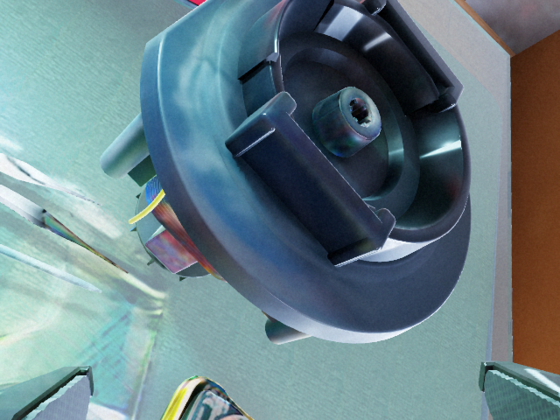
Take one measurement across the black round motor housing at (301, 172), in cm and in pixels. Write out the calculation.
Actual span: about 16.0 cm
Opposite edges: (104, 172), (471, 172)
Span in pixels = 471 - 104 = 367 px
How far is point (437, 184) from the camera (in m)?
0.27
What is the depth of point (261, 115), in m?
0.19
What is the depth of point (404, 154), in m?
0.27
